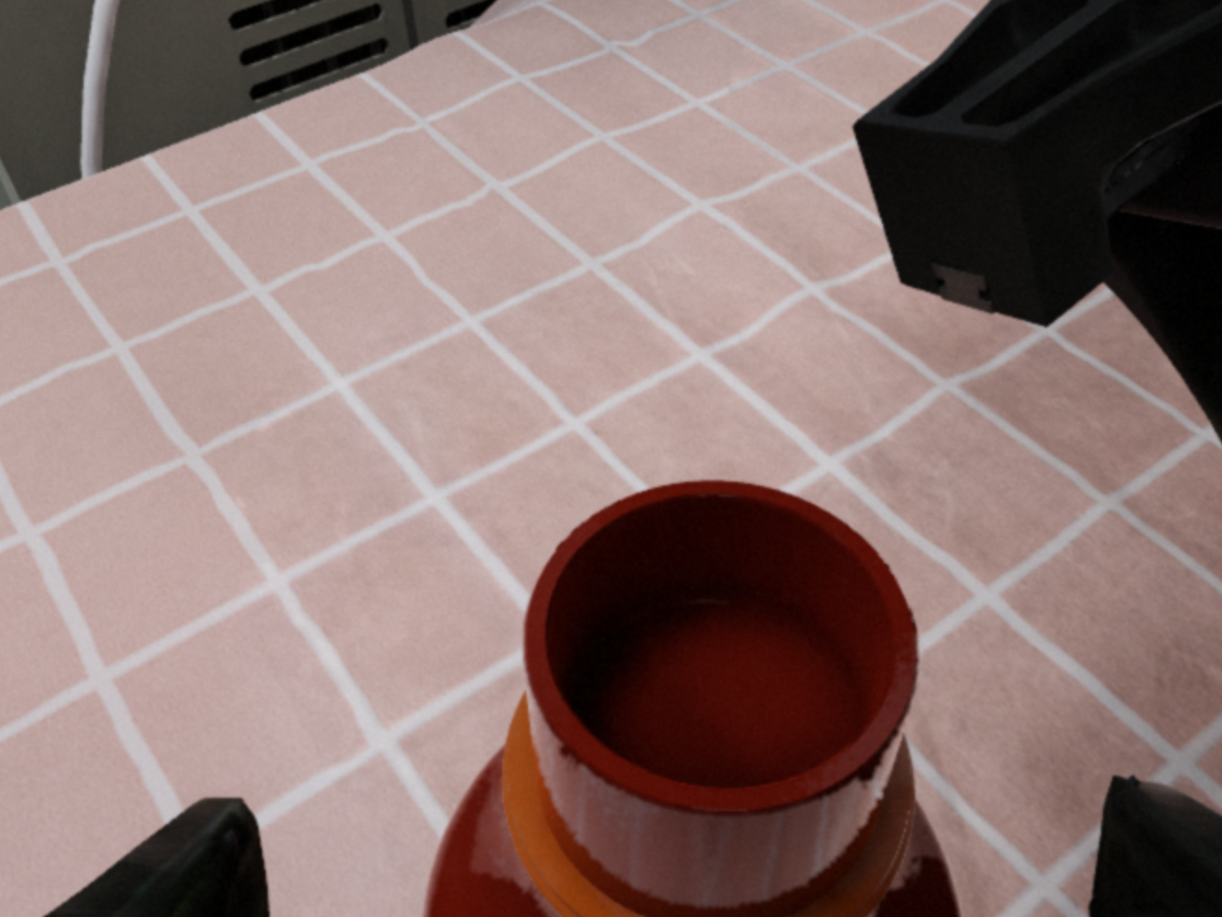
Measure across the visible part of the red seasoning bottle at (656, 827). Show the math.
Real size: about 4.5 cm
Edge pixels: (446, 827), (933, 827)
Apparent size = 933 - 446 = 487 px
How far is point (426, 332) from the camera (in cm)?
29.7
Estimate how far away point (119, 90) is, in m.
0.471
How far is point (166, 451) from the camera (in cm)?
26.9
